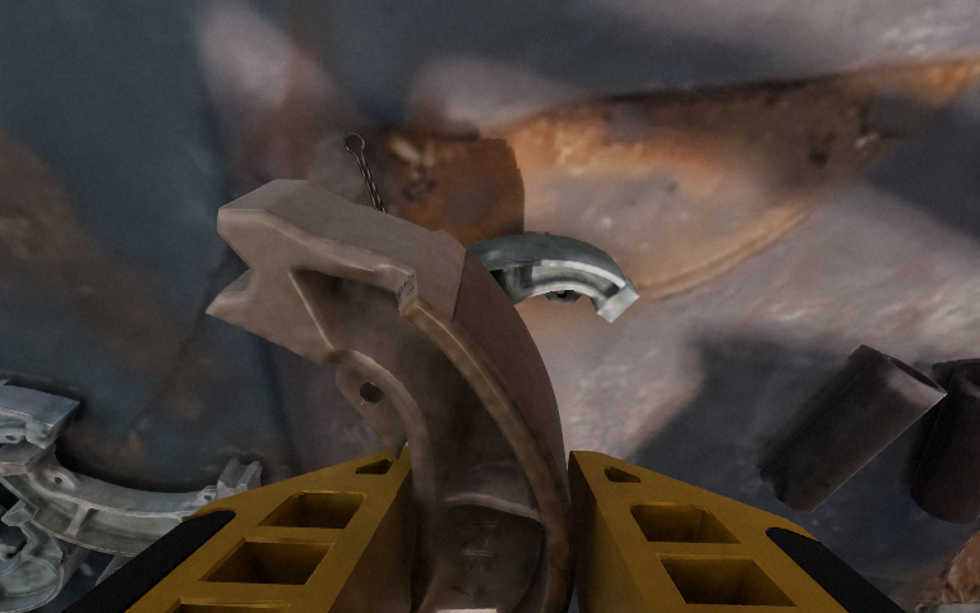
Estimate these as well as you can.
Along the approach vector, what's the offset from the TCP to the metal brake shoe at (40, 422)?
about 0.094 metres
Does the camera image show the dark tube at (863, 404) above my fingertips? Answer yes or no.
yes
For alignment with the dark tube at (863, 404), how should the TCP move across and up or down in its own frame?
right by 0.161 metres; down by 0.061 metres
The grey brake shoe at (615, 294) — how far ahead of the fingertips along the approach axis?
about 0.097 metres
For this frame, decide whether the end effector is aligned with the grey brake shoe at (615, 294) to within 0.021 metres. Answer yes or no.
no
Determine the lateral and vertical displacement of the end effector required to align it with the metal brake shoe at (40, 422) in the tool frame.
left by 0.207 metres; down by 0.072 metres
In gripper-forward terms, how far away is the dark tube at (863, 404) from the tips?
about 0.105 metres
